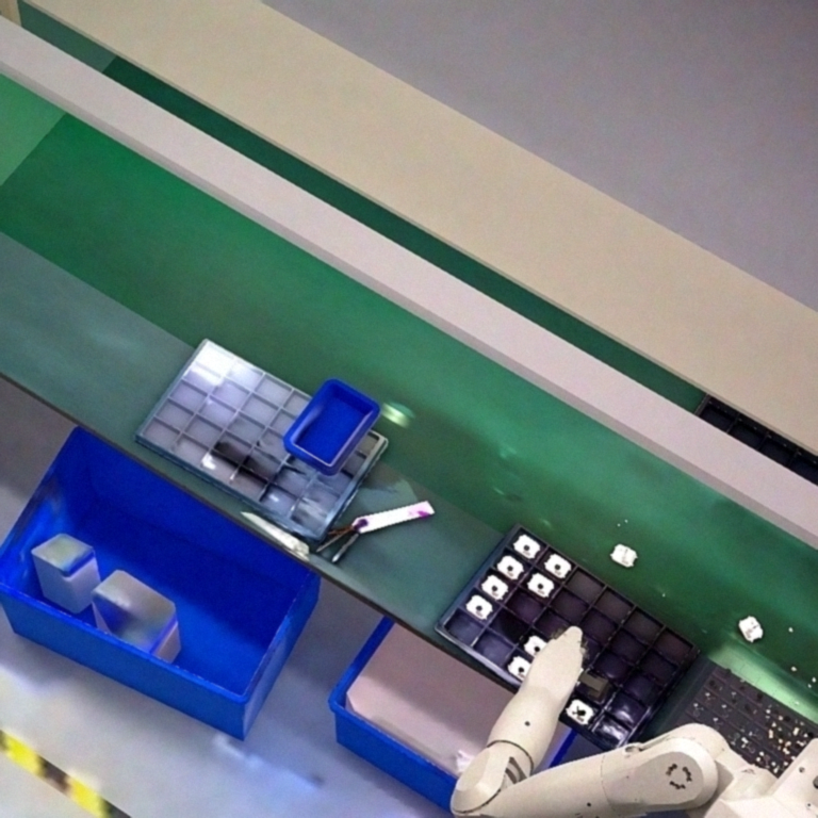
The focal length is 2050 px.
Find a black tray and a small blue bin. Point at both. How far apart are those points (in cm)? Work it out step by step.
Black tray: at (639, 651), depth: about 425.9 cm
Small blue bin: at (315, 445), depth: about 441.2 cm
Difference in the image plane: about 80.0 cm
Depth difference = 441.2 - 425.9 = 15.3 cm
Distance = sqrt(difference in the image plane^2 + depth difference^2) = sqrt(80.0^2 + 15.3^2) = 81.4 cm
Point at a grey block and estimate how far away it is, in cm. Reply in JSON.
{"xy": [72, 575], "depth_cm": 483.4}
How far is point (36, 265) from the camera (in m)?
4.613
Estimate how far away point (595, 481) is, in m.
4.450
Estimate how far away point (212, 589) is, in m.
5.083
